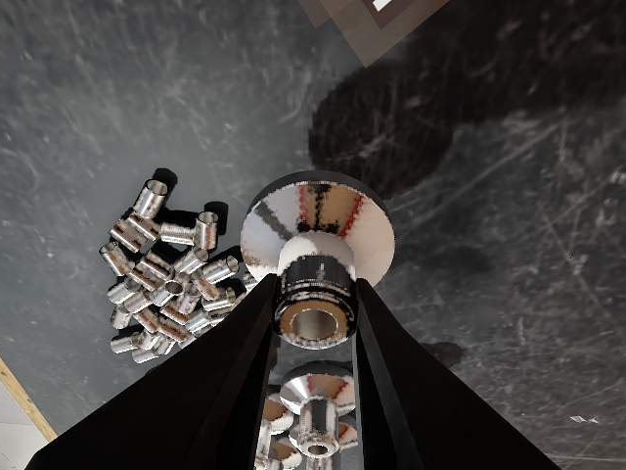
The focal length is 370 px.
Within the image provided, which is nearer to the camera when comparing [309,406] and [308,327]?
[308,327]

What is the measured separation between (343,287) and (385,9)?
9.9 centimetres

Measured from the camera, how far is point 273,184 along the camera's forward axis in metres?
0.125

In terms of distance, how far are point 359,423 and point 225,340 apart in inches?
1.89

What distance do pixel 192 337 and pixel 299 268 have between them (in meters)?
0.145

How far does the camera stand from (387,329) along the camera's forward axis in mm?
82

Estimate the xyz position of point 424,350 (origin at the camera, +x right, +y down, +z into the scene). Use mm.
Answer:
(22, 23, 74)

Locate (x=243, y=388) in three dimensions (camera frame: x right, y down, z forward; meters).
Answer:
(-0.019, 0.041, 0.099)

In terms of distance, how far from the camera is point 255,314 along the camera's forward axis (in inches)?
3.39

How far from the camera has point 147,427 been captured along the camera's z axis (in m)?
0.051

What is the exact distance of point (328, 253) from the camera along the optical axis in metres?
0.113

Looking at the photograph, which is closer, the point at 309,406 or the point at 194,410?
the point at 194,410

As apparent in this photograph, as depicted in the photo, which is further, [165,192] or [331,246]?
[165,192]

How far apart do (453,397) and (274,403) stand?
23.0 centimetres

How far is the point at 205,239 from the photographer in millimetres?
179

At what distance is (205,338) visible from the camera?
0.246 ft

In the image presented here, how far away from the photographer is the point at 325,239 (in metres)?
0.118

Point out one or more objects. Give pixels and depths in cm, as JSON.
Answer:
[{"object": "small chrome sleeve", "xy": [148, 207], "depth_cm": 17.0}, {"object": "chrome fitting", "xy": [328, 257], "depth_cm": 11.1}]
